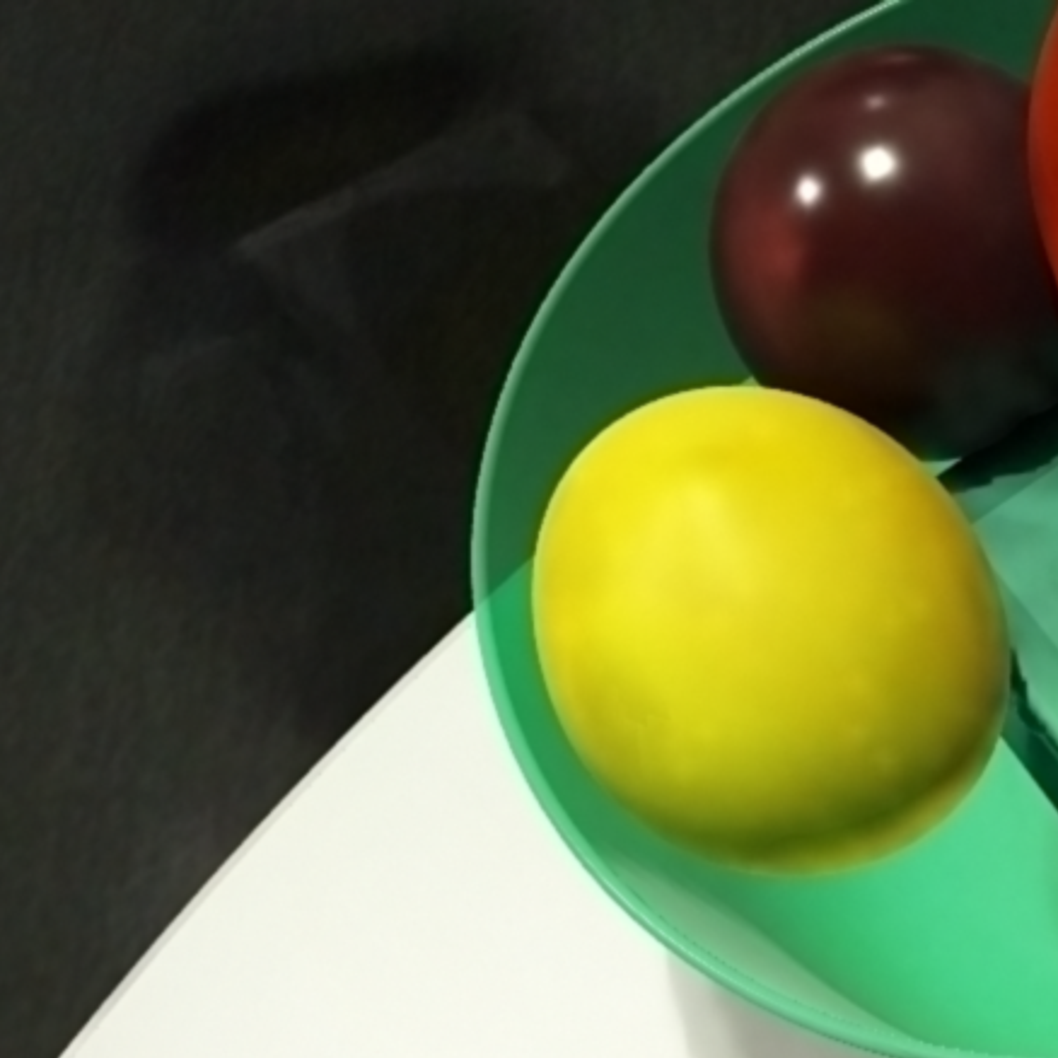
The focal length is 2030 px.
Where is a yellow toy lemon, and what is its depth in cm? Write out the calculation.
Location: (769, 547)
Opposite edges: (770, 389), (770, 873)
Size in the image = 873 - 389 = 484 px
Real size ≈ 5.3 cm
Distance = focal length · real size / size in the image = 2030 · 5.3 / 484 = 22.2 cm
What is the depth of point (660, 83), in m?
1.470
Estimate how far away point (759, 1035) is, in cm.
29.0
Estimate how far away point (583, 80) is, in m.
1.493
